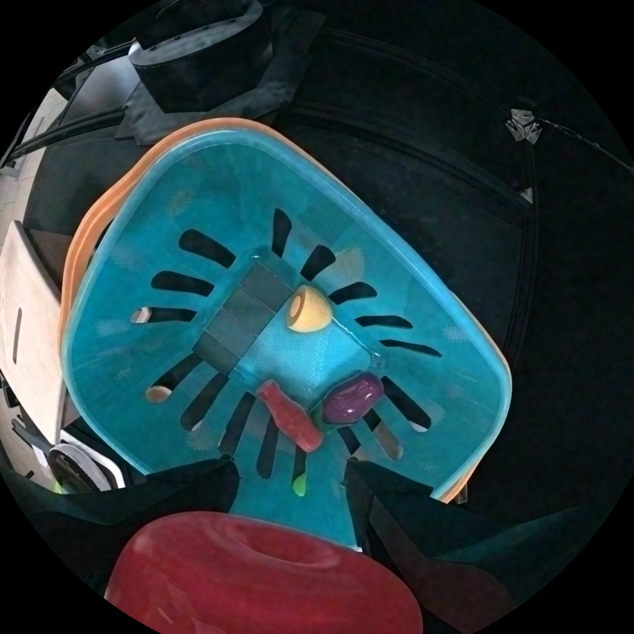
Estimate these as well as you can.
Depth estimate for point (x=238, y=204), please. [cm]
Point (x=238, y=204) sits about 13.3 centimetres away.
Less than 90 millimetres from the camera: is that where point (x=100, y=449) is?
No.
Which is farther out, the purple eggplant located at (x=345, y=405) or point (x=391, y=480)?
I think the purple eggplant located at (x=345, y=405).
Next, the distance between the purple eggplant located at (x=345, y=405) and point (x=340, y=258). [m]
Estimated: 0.127 metres.
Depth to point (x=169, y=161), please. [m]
Roughly 0.074 metres from the viewpoint.
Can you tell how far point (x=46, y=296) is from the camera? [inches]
Roughly 3.5 inches from the viewpoint.
